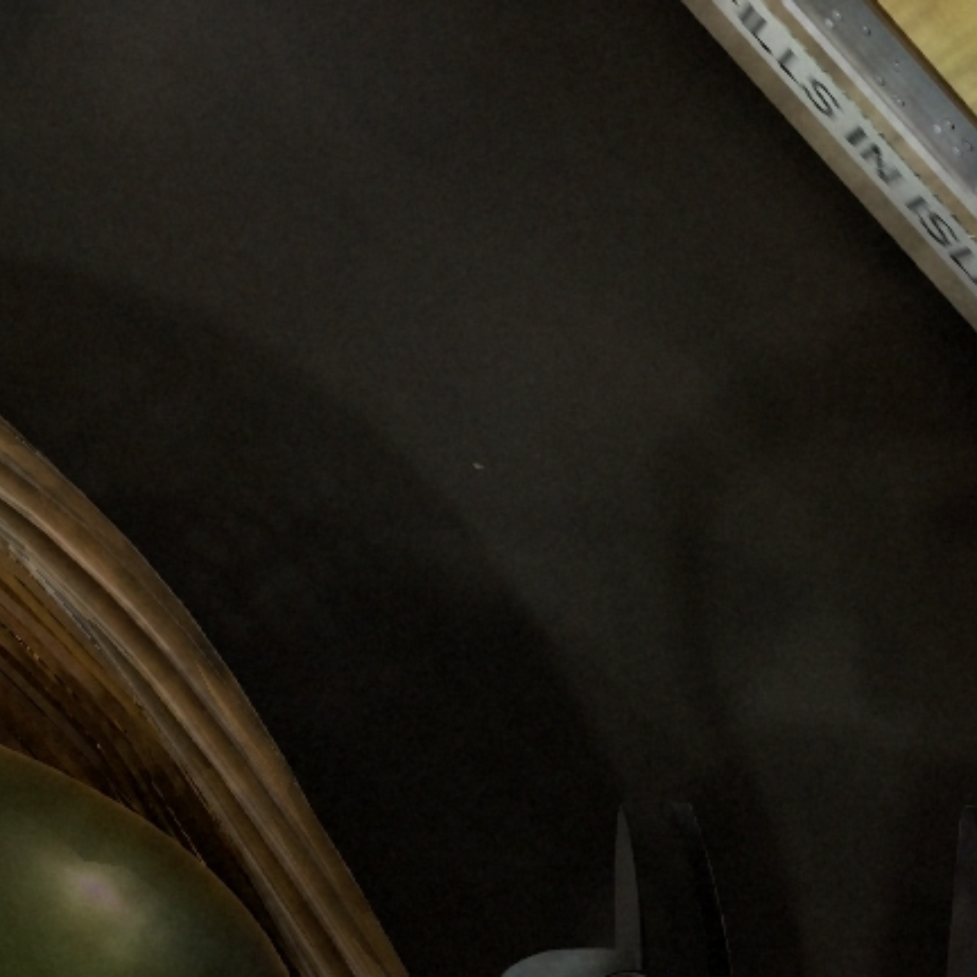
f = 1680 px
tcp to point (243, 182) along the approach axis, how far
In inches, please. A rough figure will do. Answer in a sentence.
Moving straight along its axis, the tool tip reaches the level of point (243, 182) after 2 inches.
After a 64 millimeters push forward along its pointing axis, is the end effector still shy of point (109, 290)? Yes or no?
No
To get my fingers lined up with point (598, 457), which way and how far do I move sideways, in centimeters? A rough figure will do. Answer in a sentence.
The side offset from the fingertips to point (598, 457) works out to 2 centimeters to the left.
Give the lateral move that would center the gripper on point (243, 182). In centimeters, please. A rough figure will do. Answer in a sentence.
Lining my fingers up with point (243, 182) takes a sideways move of 6 centimeters to the left.
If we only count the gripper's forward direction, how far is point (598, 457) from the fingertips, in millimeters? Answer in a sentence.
Along the tool axis, point (598, 457) sits beyond the tool tip by 47 millimeters.
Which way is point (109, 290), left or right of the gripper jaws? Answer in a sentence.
With respect to the fingers, point (109, 290) is located on the left.
